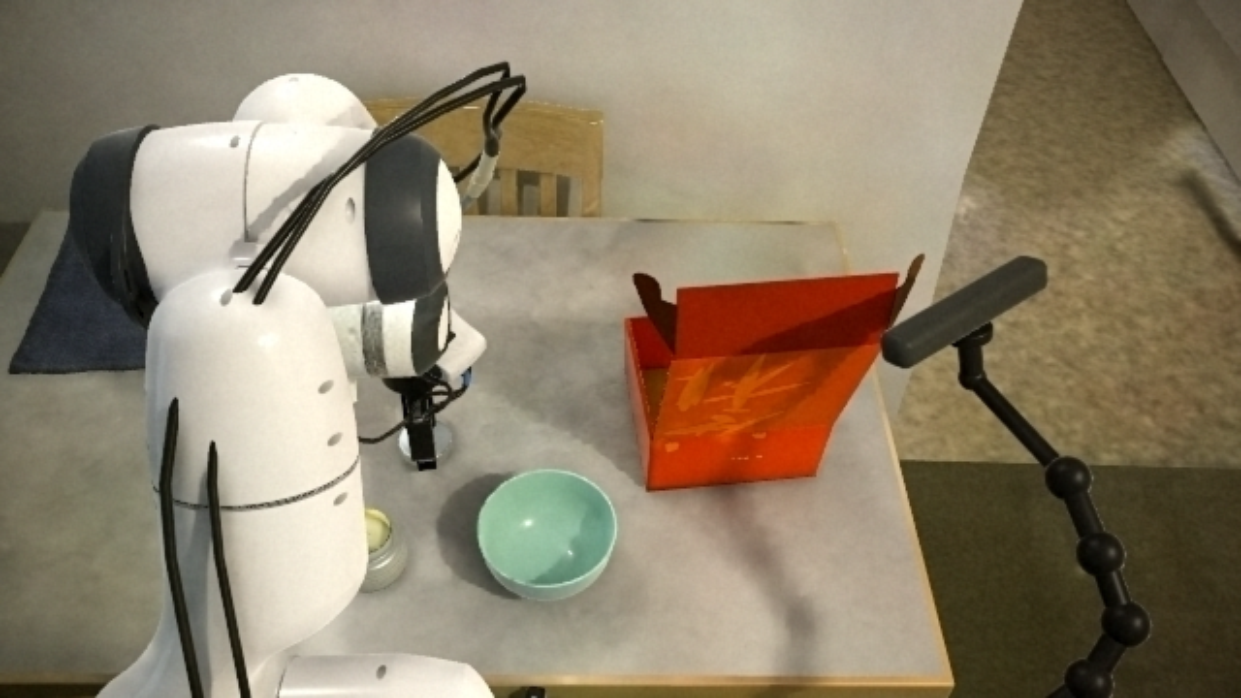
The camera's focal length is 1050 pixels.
Operator: what depth is the orange box at (x=708, y=365) at
(Unit: centimetres) Roughly is fine. Number only.
Robot: 101
Operator: how wide the mint green bowl at (x=540, y=561) is? (Unit: centimetres) Roughly is fine. Number only.
Robot: 15
Operator: Checking: how far is the mint green bowl at (x=540, y=561) from the orange box at (x=708, y=365)? (Unit: centimetres) Roughly is fine. Number only.
Robot: 32
Operator: What's the distance from my viewpoint to the mint green bowl at (x=540, y=561)? (Unit: centimetres) Roughly is fine. Number only.
Robot: 117
